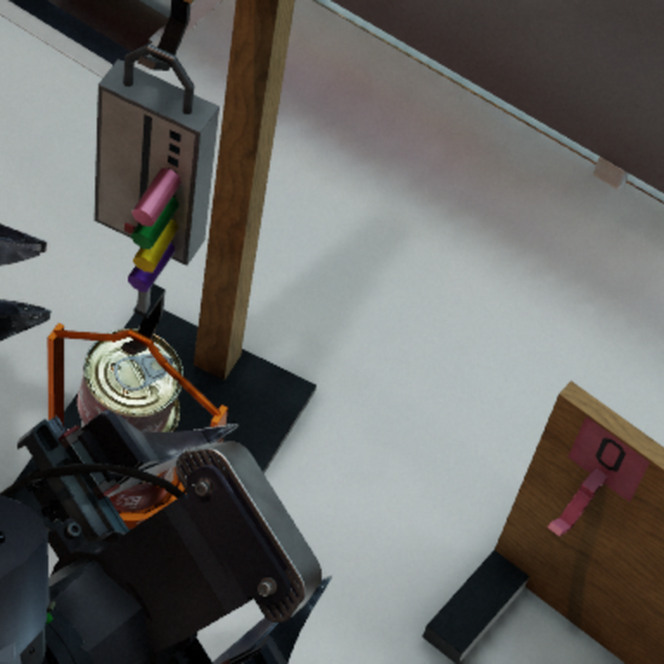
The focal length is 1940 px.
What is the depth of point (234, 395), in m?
1.198
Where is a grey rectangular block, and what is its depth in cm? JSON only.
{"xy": [147, 123], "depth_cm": 86.2}
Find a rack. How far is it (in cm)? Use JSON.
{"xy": [602, 488], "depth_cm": 102.9}
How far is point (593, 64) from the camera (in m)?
1.260
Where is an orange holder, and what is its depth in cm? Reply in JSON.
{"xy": [220, 415], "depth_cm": 103.8}
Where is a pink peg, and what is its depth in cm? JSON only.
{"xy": [151, 201], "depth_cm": 86.7}
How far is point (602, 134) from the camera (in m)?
1.300
